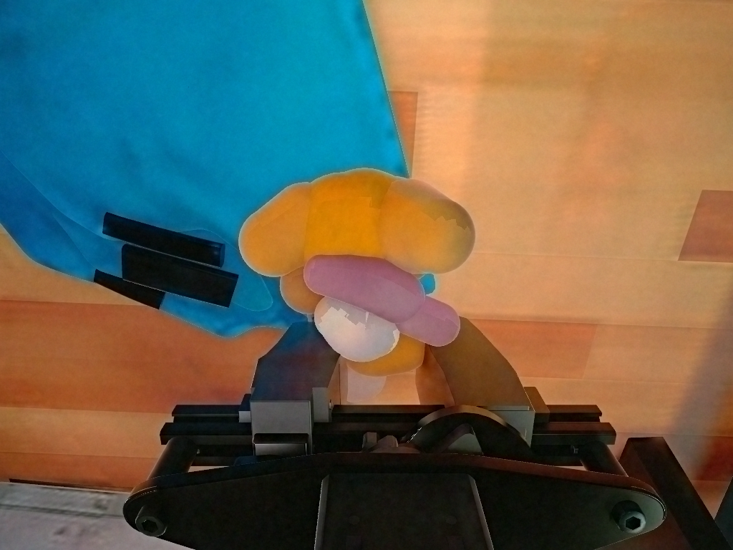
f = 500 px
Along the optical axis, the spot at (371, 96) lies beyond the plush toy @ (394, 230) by 2 inches.
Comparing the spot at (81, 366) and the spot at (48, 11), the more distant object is the spot at (81, 366).
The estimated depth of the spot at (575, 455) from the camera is 4 inches.
